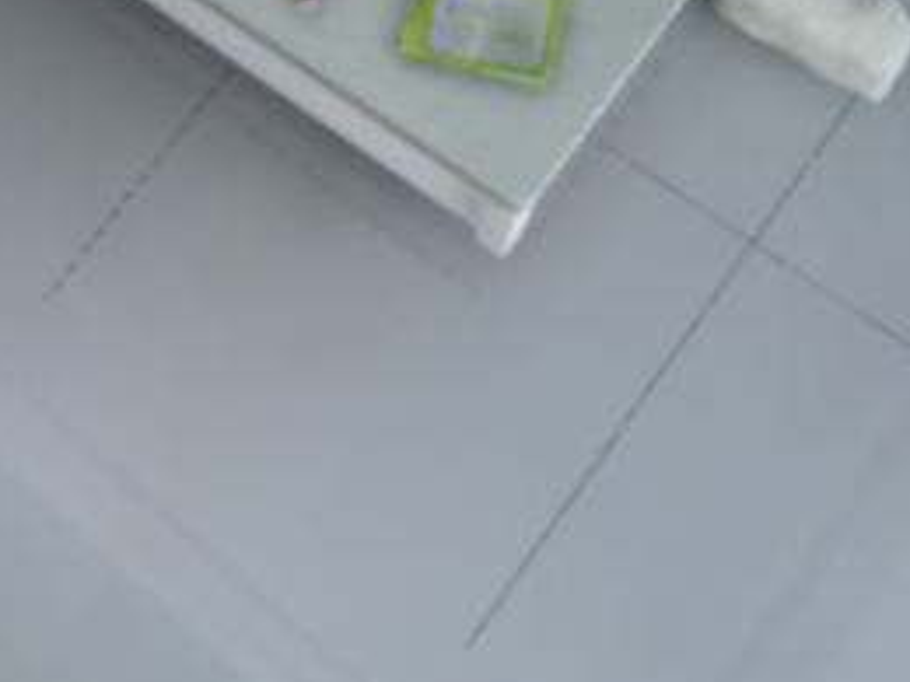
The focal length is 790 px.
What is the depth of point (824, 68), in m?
1.144
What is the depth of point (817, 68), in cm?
115.2
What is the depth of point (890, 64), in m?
1.108
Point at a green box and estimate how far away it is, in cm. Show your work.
Position in the image: (505, 26)
Edge pixels: (409, 10), (555, 39)
Size in pixels = sqrt((555 - 409)**2 + (39 - 10)**2) = 149 px
True size ~ 14.0 cm
Distance from the camera = focal length * true size / size in pixels = 790 * 14.0 / 149 = 74.2 cm
